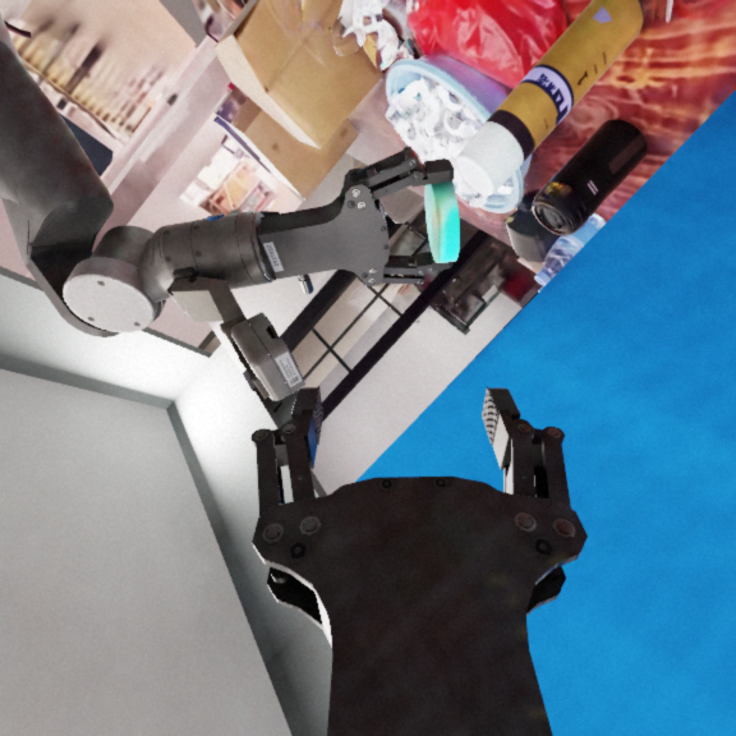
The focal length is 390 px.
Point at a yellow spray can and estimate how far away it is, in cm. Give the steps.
Pixel: (529, 106)
Edges: (548, 50), (590, 88)
Size in the image = sqrt((590 - 548)**2 + (88 - 50)**2) = 57 px
True size ~ 6.4 cm
Depth = focal length * true size / size in the image = 390 * 6.4 / 57 = 43.8 cm
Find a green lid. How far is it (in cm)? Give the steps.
Pixel: (437, 219)
Edges: (438, 183), (448, 261)
Size in the image = sqrt((448 - 438)**2 + (261 - 183)**2) = 79 px
True size ~ 5.6 cm
Depth = focal length * true size / size in the image = 390 * 5.6 / 79 = 27.6 cm
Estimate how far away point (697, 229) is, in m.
0.37
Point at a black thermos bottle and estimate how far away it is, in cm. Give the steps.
Pixel: (611, 169)
Edges: (582, 145), (622, 182)
Size in the image = sqrt((622 - 582)**2 + (182 - 145)**2) = 54 px
True size ~ 8.0 cm
Depth = focal length * true size / size in the image = 390 * 8.0 / 54 = 57.8 cm
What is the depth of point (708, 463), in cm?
31.0
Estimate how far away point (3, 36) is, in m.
0.28
